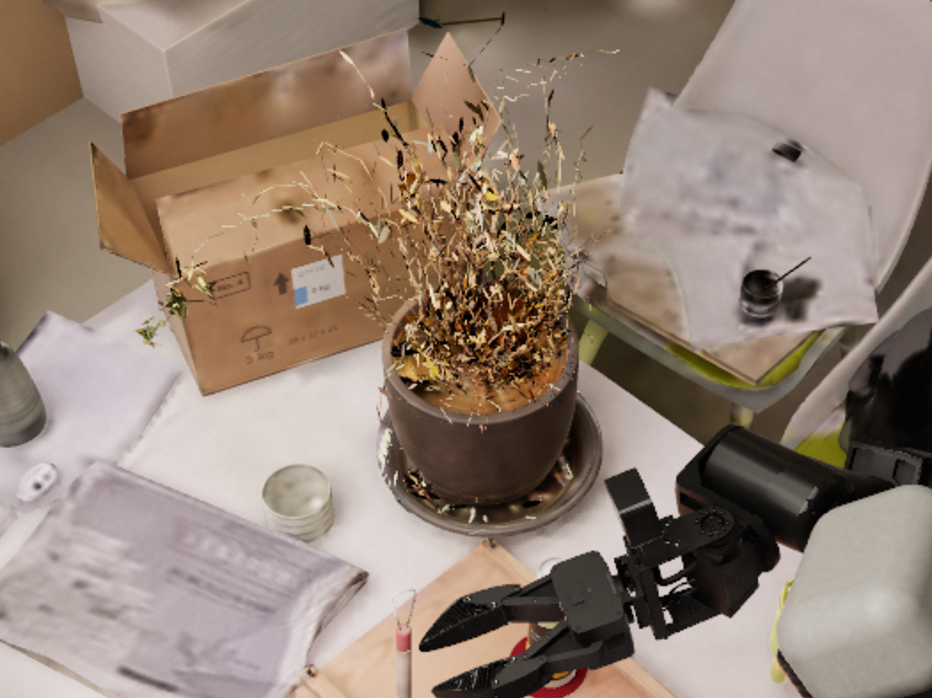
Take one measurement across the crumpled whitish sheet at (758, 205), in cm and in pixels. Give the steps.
True size ≈ 38.9 cm
Opposite edges: (626, 226), (862, 189)
Size in pixels = sqrt((862 - 626)^2 + (226 - 189)^2) = 239 px
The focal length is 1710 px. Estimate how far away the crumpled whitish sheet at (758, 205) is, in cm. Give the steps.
Distance from the camera = focal length * true size / size in pixels = 1710 * 38.9 / 239 = 278.3 cm
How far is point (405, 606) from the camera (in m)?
2.003
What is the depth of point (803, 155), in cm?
281.1
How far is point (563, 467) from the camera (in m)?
2.123
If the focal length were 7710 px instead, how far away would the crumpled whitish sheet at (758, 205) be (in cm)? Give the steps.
Distance from the camera = focal length * true size / size in pixels = 7710 * 38.9 / 239 = 1254.9 cm
